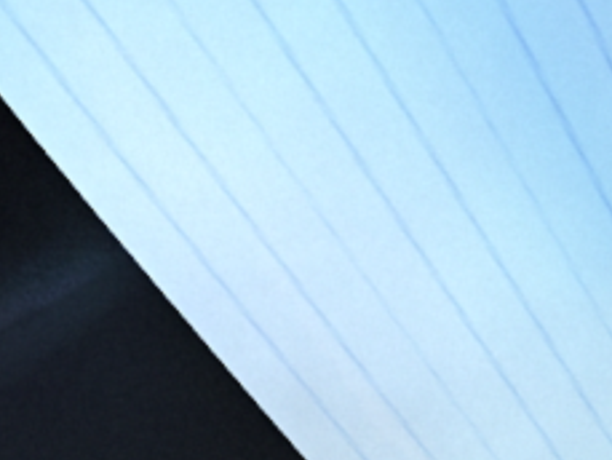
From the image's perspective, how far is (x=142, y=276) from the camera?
15.6 centimetres

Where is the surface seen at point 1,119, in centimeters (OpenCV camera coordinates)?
(-4.7, -1.7, 14.4)

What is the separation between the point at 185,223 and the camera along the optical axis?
0.114m

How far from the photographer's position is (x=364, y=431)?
0.130m

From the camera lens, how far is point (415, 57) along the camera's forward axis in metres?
0.112

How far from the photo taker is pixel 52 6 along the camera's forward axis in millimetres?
104

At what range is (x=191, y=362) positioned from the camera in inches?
6.43

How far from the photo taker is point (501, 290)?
125 mm

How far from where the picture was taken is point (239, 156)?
0.368ft

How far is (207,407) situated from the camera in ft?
0.548
